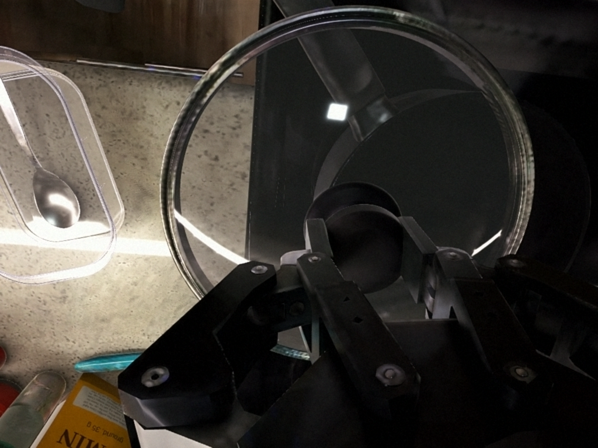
Let me know the depth of the spice jar @ (23, 421).
A. 403 millimeters
B. 227 millimeters
C. 716 millimeters
D. 1272 millimeters
Answer: A. 403 millimeters
From the camera, how far is point (131, 432)?
A. 163 millimeters
B. 314 millimeters
C. 84 millimeters
D. 44 millimeters
Answer: C. 84 millimeters
If I'm looking through this camera, how far away is the teal rod @ (113, 361)?
A. 453 millimeters
B. 238 millimeters
C. 864 millimeters
Answer: A. 453 millimeters
